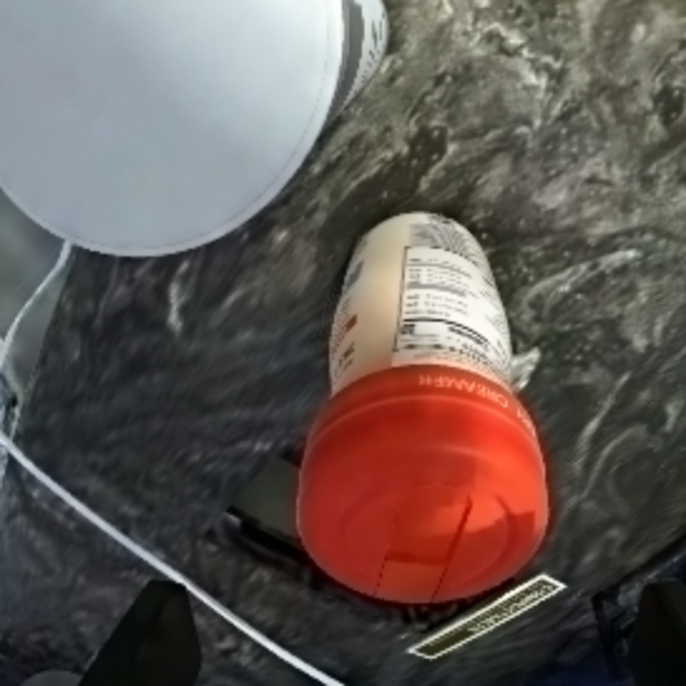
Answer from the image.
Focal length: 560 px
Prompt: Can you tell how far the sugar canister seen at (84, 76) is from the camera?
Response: 8 cm

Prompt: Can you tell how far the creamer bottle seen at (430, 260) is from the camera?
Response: 21 cm

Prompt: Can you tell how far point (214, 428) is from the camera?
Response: 37 cm

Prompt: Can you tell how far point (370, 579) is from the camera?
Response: 16 cm

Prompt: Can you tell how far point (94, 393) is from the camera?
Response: 36 cm

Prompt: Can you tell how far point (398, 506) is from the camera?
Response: 14 cm

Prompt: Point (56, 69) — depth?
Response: 8 cm

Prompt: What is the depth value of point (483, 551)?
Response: 14 cm

